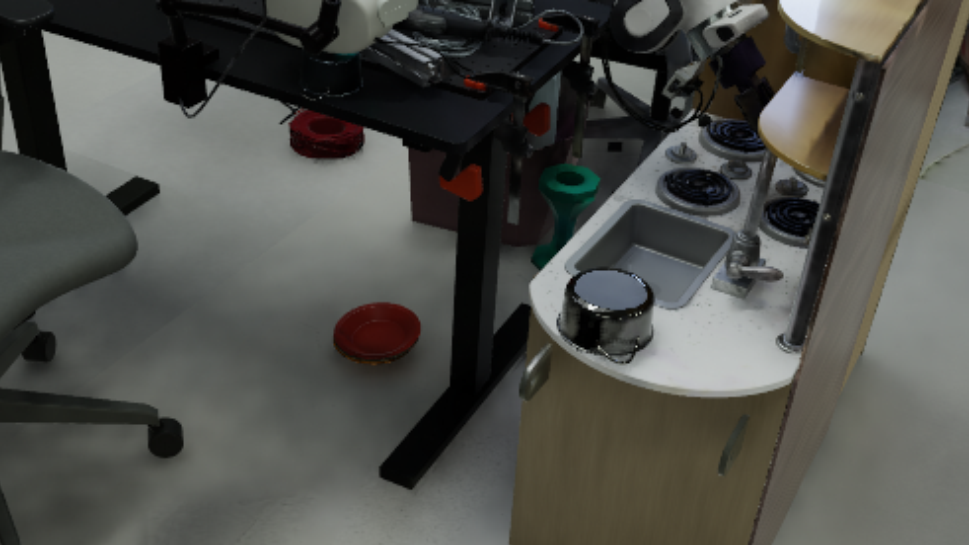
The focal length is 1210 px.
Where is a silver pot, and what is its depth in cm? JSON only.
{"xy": [604, 293], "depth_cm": 157.6}
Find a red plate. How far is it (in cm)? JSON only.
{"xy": [383, 324], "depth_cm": 250.1}
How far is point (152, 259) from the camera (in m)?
2.67
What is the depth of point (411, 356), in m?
2.47
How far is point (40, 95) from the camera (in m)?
2.43
